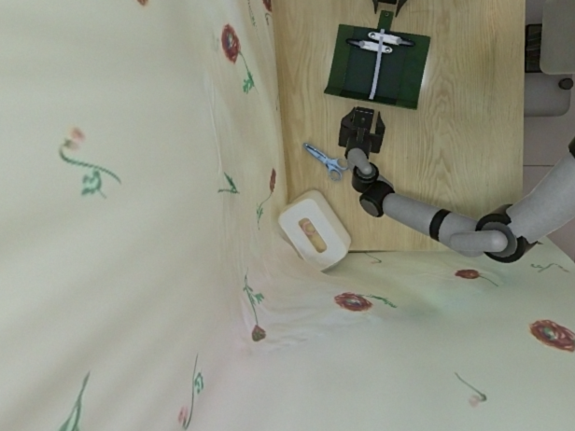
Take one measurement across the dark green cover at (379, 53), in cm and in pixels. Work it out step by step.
Physical span ≈ 22.2 cm
Endpoints: (370, 102), (388, 11)
Span in pixels = √((388 − 370)² + (102 − 11)²) = 93 px
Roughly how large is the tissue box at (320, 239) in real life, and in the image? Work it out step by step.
Physical span ≈ 19.3 cm
Endpoints: (294, 199), (336, 262)
Span in pixels = √((336 − 294)² + (262 − 199)²) = 76 px
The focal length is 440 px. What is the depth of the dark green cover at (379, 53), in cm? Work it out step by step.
Distance from the camera = focal length × physical span / span in pixels = 440 × 22.2 / 93 = 105.0 cm
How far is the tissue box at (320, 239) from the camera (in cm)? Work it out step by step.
Distance from the camera = focal length × physical span / span in pixels = 440 × 19.3 / 76 = 111.7 cm
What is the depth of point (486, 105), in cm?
108.1
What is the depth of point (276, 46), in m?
1.126
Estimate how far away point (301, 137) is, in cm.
116.2
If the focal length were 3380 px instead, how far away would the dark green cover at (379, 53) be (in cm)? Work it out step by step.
Distance from the camera = focal length × physical span / span in pixels = 3380 × 22.2 / 93 = 806.8 cm
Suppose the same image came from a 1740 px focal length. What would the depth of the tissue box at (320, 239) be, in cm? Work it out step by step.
Distance from the camera = focal length × physical span / span in pixels = 1740 × 19.3 / 76 = 441.9 cm
